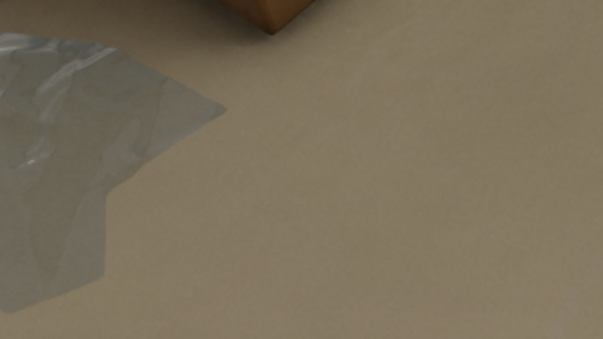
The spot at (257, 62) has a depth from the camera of 0.439 m.
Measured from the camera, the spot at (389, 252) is 0.372 m away.
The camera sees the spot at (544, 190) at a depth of 0.372 m.
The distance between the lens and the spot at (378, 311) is 0.359 m.
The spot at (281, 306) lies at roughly 0.369 m from the camera.
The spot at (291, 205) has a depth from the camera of 0.393 m.
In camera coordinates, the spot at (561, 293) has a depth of 0.348 m.
